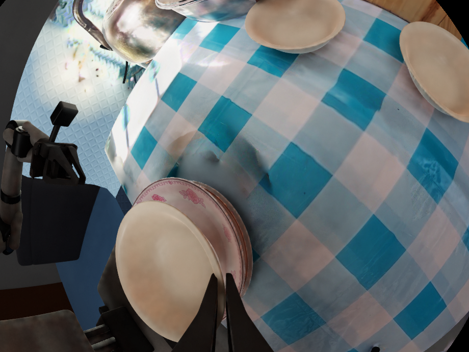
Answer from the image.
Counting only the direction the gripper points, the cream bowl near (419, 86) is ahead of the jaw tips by 2.3in.
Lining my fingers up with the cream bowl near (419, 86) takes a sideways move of 6.9in to the right.
